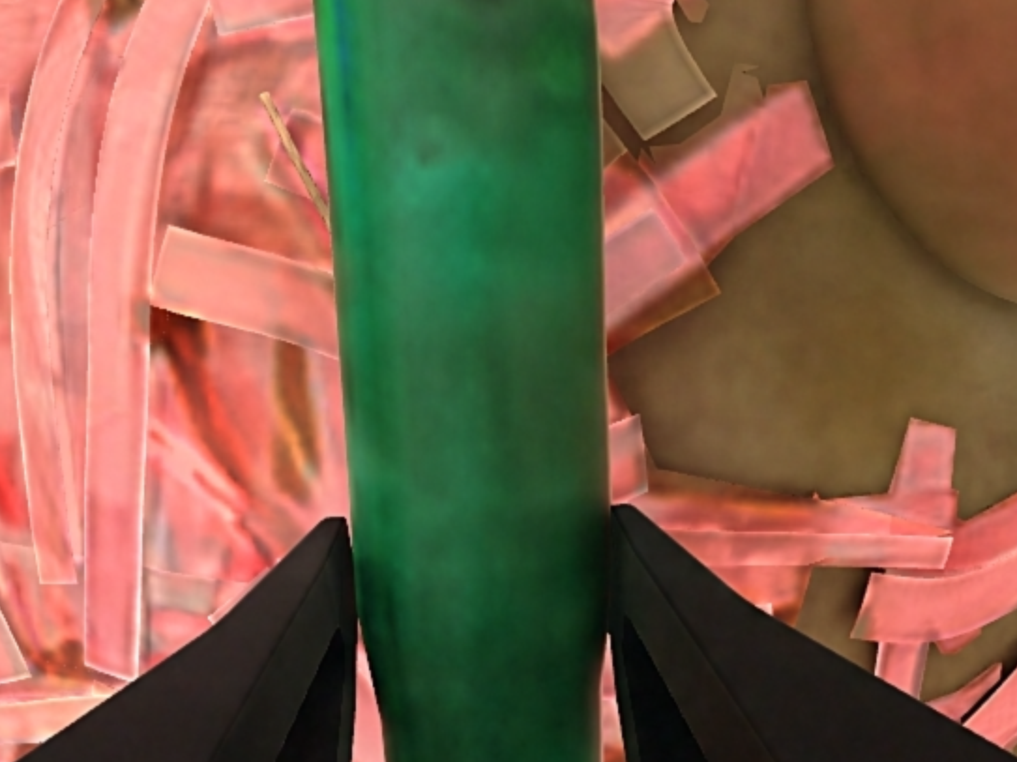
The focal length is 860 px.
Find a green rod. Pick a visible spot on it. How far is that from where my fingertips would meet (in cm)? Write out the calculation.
Where the fingertips would meet: at (479, 547), depth ~ 11.3 cm
Green rod: at (514, 712), depth ~ 10.2 cm
Ahead = object depth - fingertip depth = 10.2 - 11.3 = -1.1 cm
Right of the fingertips ~ 0.4 cm
Down from the fingertips ~ 1.9 cm
Total distance = sqrt(ahead**2 + right**2 + down**2) = sqrt((-1.1)**2 + 0.4**2 + 1.9**2) = 2.2 cm
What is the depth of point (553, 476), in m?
0.099
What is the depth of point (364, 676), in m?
0.166
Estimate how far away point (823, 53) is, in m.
0.145
